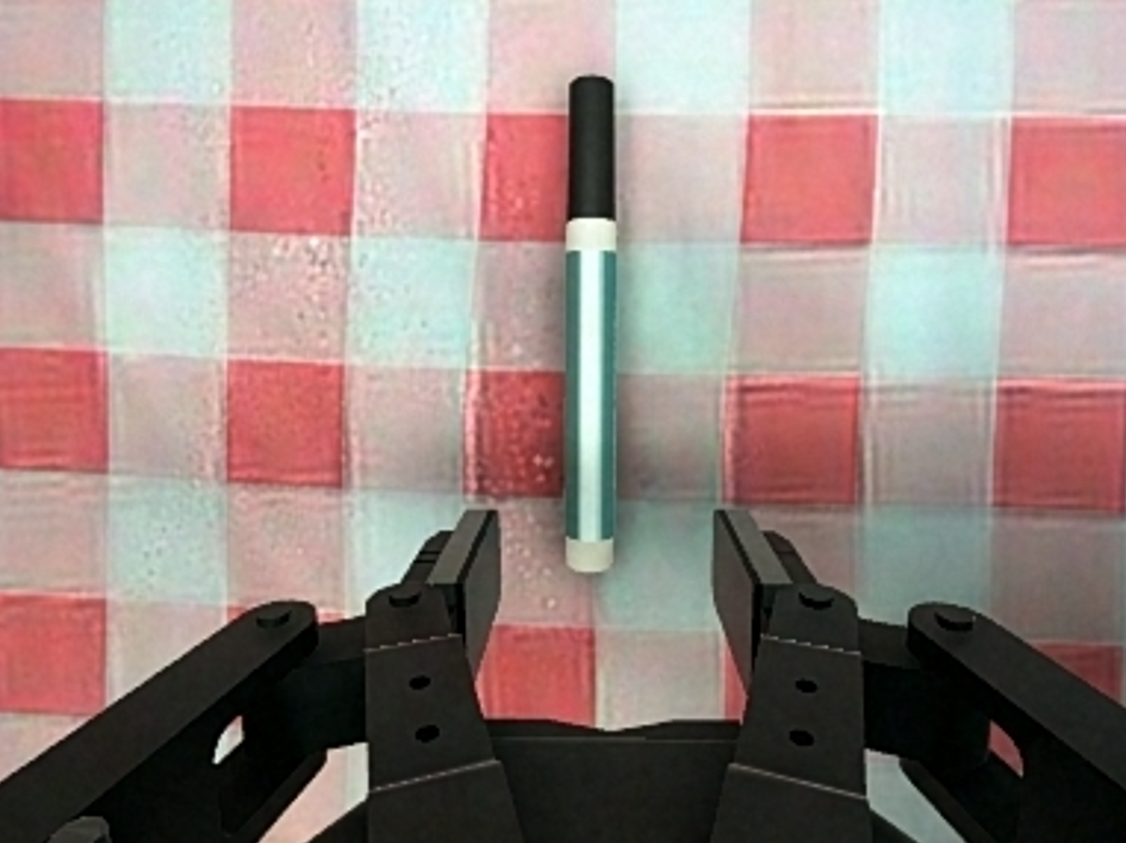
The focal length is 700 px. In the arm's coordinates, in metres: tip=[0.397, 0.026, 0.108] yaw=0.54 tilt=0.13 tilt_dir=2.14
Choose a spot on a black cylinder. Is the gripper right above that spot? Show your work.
Black cylinder: at (591, 151)
Spot straight below the gripper: (605, 496)
Error right in the image: about -0.004 m
Error up in the image: about 0.103 m
Image right, in the arm's axes = (cos(yaw), sin(yaw)) = (cos(0.54), sin(0.54)) = (0.858, 0.514)
Image up, in the arm's axes = (-sin(yaw), cos(yaw)) = (-0.514, 0.858)
Move = error right * image right + error up * image up = -0.004 * (0.858, 0.514) + 0.103 * (-0.514, 0.858) = (-0.056, 0.086) m
Goal = tip + move = (0.397, 0.026) + (-0.056, 0.086) = (0.341, 0.112) m
Length of the move = sqrt((-0.056)^2 + 0.086^2) = 0.103 m
Lined up (within 0.02 m)? 0.103 >= 0.02, so no
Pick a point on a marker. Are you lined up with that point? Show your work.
Marker: at (585, 284)
Spot straight below the gripper: (605, 496)
Error right in the image: about -0.006 m
Error up in the image: about 0.064 m
Image right, in the arm's axes = (cos(yaw), sin(yaw)) = (cos(0.54), sin(0.54)) = (0.858, 0.514)
Image up, in the arm's axes = (-sin(yaw), cos(yaw)) = (-0.514, 0.858)
Move = error right * image right + error up * image up = -0.006 * (0.858, 0.514) + 0.064 * (-0.514, 0.858) = (-0.038, 0.052) m
Goal = tip + move = (0.397, 0.026) + (-0.038, 0.052) = (0.359, 0.078) m
Length of the move = sqrt((-0.038)^2 + 0.052^2) = 0.064 m
Lined up (within 0.02 m)? 0.064 >= 0.02, so no
